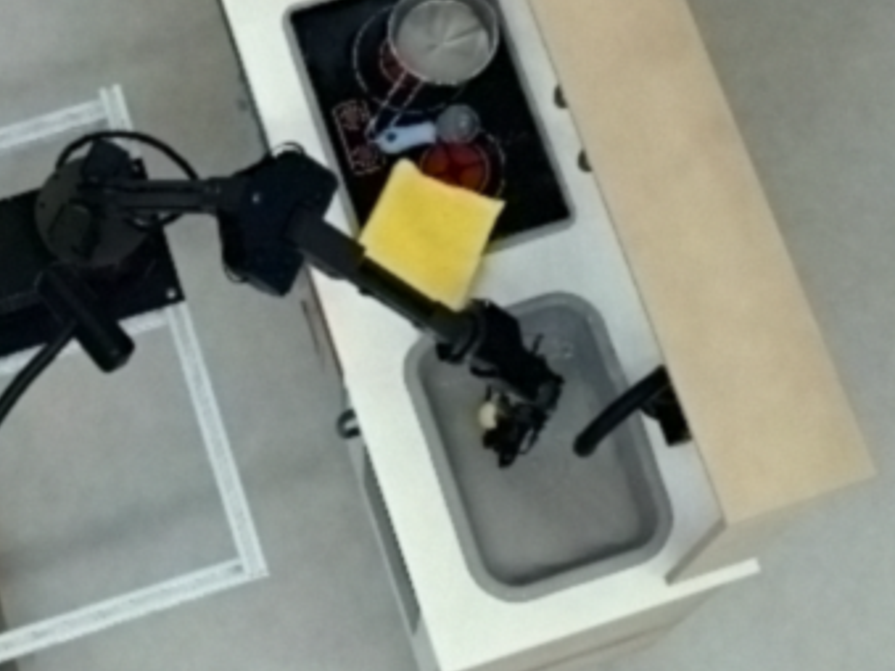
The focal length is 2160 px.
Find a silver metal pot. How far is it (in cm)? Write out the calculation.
Position in the image: (447, 51)
Edges: (390, 16), (440, 89)
Size in pixels = sqrt((440 - 390)^2 + (89 - 16)^2) = 88 px
Physical size: about 8.0 cm
Distance from the camera = focal length * physical size / size in pixels = 2160 * 8.0 / 88 = 196.4 cm
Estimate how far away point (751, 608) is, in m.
2.480
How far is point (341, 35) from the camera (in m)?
1.979
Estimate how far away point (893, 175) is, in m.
2.656
